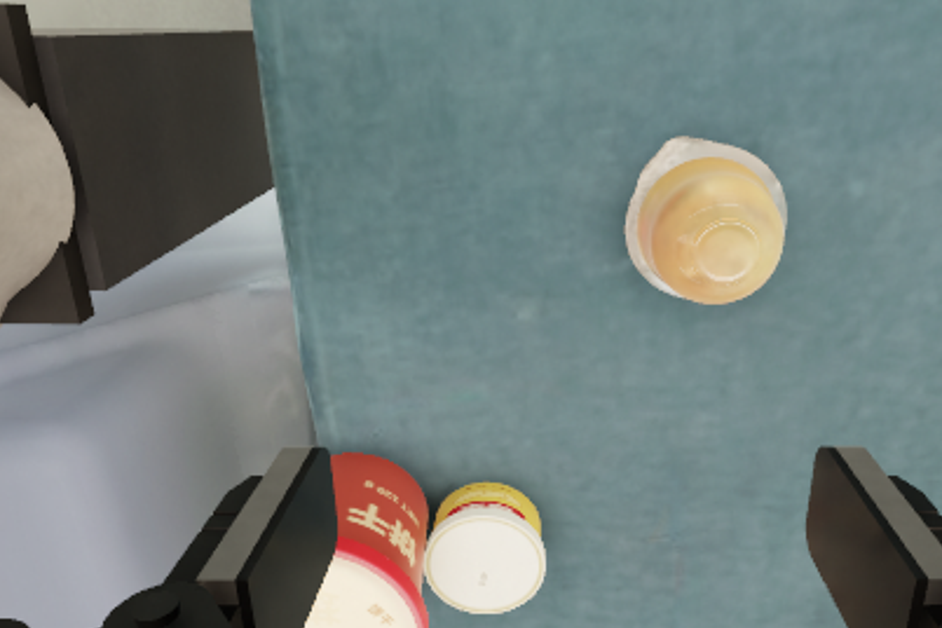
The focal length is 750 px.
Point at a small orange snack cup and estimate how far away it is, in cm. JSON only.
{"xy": [708, 209], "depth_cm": 37.4}
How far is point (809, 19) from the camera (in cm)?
38.8
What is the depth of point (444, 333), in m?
0.452
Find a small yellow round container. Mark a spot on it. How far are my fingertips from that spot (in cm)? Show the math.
Where the fingertips would meet: at (571, 473), depth ≈ 14.0 cm
Small yellow round container: at (504, 502), depth ≈ 47.3 cm
Ahead = object depth - fingertip depth = 47.3 - 14.0 = 33.3 cm
Right of the fingertips ≈ -3.2 cm
Down from the fingertips ≈ 8.5 cm
Distance = sqrt(ahead^2 + right^2 + down^2) = sqrt(33.3^2 + (-3.2)^2 + 8.5^2) = 34.5 cm
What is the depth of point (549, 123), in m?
0.406
